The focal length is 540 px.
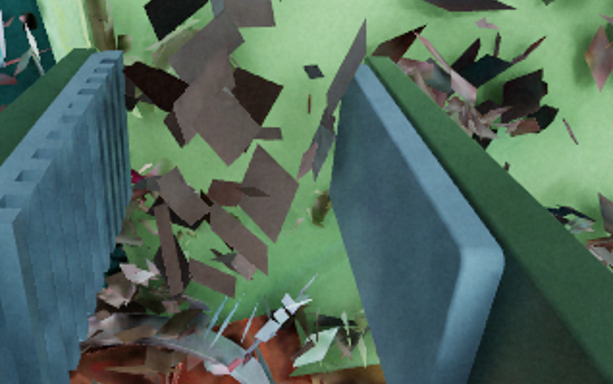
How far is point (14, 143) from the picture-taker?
0.047 meters

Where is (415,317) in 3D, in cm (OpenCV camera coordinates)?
(0.9, 1.1, 5.0)

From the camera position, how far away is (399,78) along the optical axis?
7.2 cm

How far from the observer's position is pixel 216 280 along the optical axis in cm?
7.4

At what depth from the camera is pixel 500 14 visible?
120mm

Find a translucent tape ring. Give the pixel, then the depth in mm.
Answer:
[251, 377], 152 mm

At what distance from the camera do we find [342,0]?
0.373 feet

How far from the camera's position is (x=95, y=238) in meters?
0.062

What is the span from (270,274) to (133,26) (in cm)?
7.5

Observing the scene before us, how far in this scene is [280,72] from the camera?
0.120 m

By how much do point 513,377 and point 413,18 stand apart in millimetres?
93

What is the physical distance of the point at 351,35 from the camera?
0.118m

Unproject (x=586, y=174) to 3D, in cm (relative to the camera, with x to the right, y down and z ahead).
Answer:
(6.8, -0.5, 14.2)

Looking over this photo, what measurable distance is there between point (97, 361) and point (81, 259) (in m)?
0.117

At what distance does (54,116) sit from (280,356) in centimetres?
12.6
